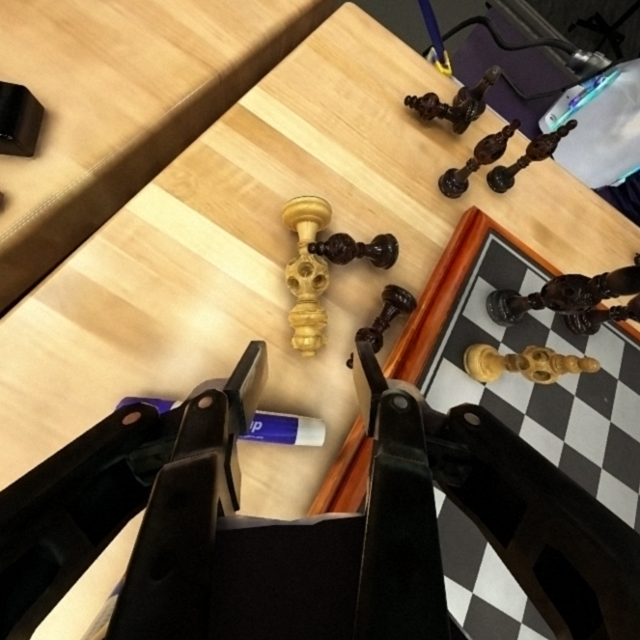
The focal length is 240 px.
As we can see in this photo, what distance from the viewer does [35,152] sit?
0.15 meters

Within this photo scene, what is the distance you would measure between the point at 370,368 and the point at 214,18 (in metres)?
0.34

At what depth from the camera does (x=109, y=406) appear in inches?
5.69

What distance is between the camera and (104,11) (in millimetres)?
179

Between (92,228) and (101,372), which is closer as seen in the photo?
(101,372)

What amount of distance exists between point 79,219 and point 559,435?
0.40 meters

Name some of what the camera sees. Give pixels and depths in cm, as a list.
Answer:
- dark chessman (397,299): 16.8 cm

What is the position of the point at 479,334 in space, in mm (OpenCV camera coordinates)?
(125, 9, 185)

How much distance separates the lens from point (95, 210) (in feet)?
0.58

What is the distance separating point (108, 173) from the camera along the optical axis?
0.554ft

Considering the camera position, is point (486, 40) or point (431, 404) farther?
point (486, 40)

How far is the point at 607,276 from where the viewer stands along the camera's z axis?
0.13 meters

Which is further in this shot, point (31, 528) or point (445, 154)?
point (445, 154)

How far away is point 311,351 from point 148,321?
109 mm

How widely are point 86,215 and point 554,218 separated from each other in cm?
44.6

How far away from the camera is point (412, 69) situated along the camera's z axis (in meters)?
0.24

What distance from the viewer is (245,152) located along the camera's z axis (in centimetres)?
18.8

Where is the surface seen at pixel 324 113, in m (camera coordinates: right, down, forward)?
(0.005, -0.196, 0.210)
